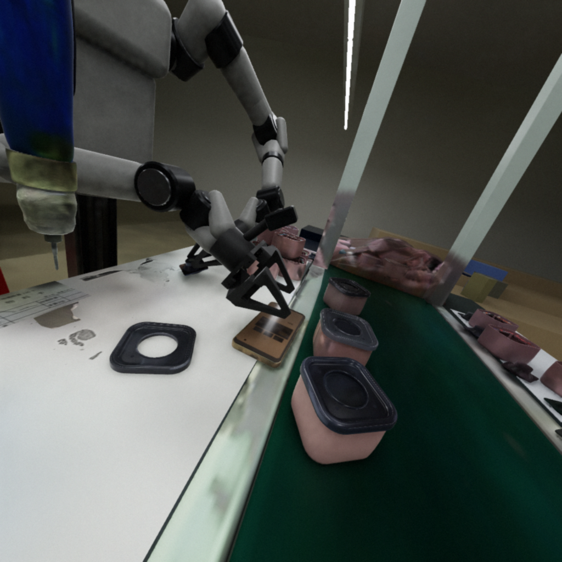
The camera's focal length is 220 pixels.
> What's the length of the vector from the phone near (276, 337) to the pink housing near (503, 341)?
About 0.569 m apart.
> What's the length of the vector from the pink speaker near (333, 410) to the point at (411, 551)?
About 0.117 m apart.
> What's the length of the vector from the point at (246, 354) to the point at (108, 15)?
About 0.635 m apart.
> What's the length of the vector from the point at (202, 343) to the point at (203, 456)?
About 0.150 m apart.
> What's the length of the vector from the point at (95, 375) to the point at (8, 361)?
About 0.083 m apart.
> Estimate depth: the point at (108, 15).
Approximately 0.393 m.
> I need to know: is the pink speaker near (333, 410) nearer the camera than the pink housing near (503, 341) is? Return a boolean.
True
